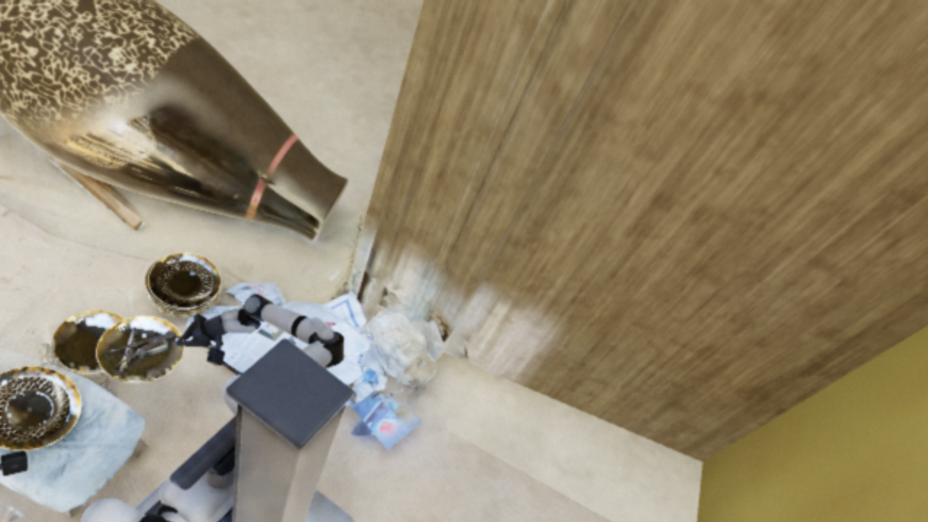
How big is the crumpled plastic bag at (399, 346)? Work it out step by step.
Real span ≈ 28.7 cm
Endpoints: (375, 314), (425, 382)
Apparent span = √((425 − 375)² + (382 − 314)²) = 84 px
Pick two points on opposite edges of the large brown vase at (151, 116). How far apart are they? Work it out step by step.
Real span ≈ 56.5 cm
Endpoints: (116, 186), (195, 30)
Apparent span = √((195 − 116)² + (186 − 30)²) = 175 px
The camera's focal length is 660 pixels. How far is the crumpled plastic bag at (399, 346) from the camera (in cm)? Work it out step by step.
Distance = focal length × real span ÷ apparent span = 660 × 28.7 ÷ 84 = 225.5 cm
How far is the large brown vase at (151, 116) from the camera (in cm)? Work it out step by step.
Distance = focal length × real span ÷ apparent span = 660 × 56.5 ÷ 175 = 213.1 cm
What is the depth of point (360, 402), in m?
2.178
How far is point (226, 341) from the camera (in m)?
2.121
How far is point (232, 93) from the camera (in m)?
2.145
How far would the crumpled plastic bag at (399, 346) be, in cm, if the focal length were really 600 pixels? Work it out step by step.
Distance = focal length × real span ÷ apparent span = 600 × 28.7 ÷ 84 = 205.0 cm
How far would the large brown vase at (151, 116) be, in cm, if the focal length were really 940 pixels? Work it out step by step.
Distance = focal length × real span ÷ apparent span = 940 × 56.5 ÷ 175 = 303.5 cm
